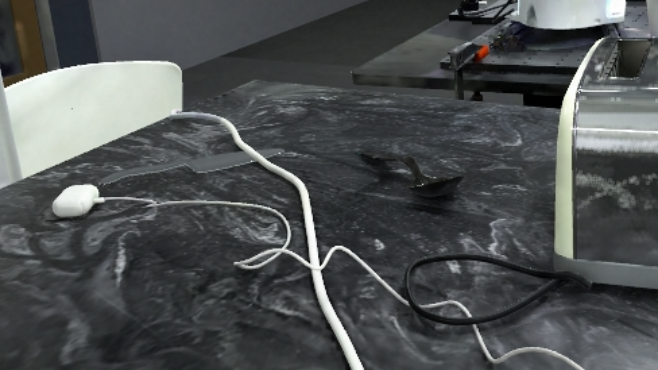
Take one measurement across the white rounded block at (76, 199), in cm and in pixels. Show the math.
True size: about 5.7 cm
Edges: (55, 214), (96, 187)
Apparent size = sqrt((96 - 55)^2 + (214 - 187)^2) = 49 px
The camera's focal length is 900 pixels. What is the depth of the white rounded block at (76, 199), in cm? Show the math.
Distance = focal length * true size / apparent size = 900 * 5.7 / 49 = 104.7 cm
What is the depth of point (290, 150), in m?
1.19
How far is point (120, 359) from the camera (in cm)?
73.9
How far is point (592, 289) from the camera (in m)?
0.77
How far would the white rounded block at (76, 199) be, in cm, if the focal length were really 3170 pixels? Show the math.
Distance = focal length * true size / apparent size = 3170 * 5.7 / 49 = 368.8 cm
